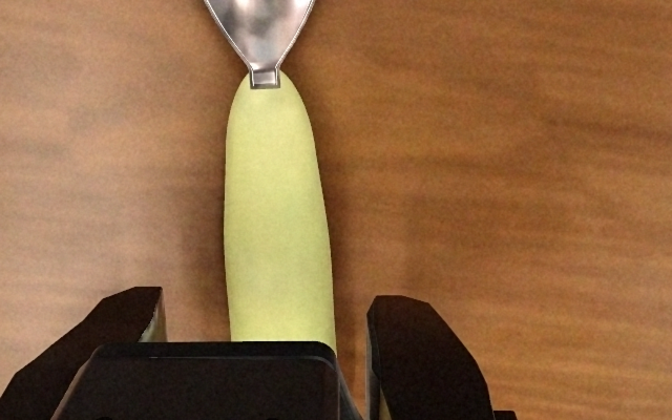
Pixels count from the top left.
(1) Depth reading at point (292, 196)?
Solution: ~5.9 inches.
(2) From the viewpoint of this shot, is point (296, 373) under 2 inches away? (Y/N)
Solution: N.
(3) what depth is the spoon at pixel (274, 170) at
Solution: ~5.8 inches.
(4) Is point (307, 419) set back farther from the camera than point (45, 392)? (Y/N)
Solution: N.
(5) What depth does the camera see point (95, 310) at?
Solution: ~5.7 inches.
